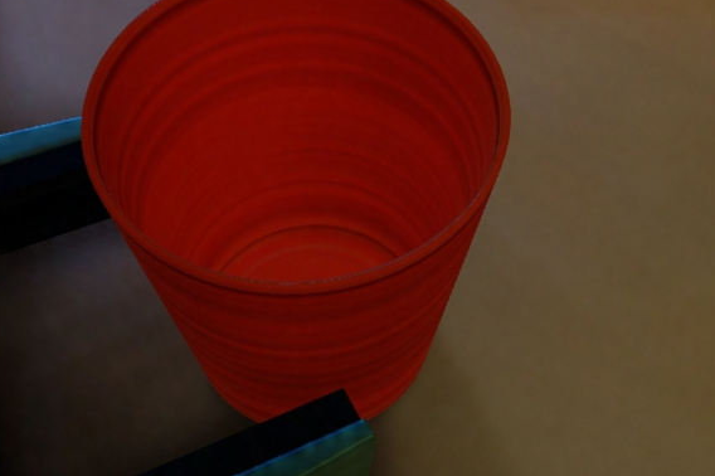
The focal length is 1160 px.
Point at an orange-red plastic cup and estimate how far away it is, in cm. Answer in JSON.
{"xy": [306, 233], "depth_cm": 28.9}
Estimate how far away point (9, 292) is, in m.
0.282
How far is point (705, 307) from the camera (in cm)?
27.9
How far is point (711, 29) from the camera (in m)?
0.335
